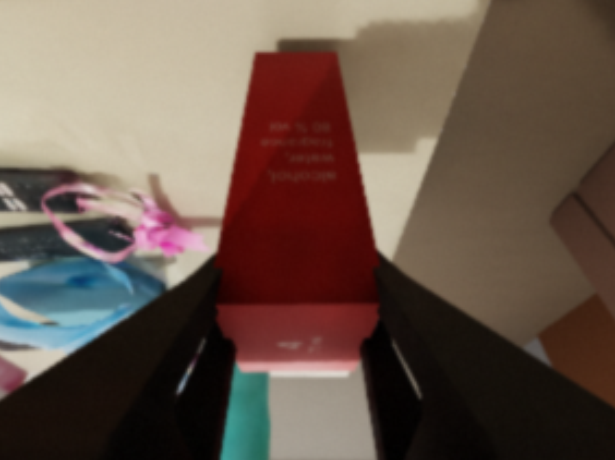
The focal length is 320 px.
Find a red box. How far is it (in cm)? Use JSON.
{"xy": [297, 125], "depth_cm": 12.4}
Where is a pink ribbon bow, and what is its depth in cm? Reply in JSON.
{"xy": [153, 234], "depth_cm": 28.1}
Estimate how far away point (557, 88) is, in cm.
104.9
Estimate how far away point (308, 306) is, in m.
0.077
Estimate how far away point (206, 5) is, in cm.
17.6
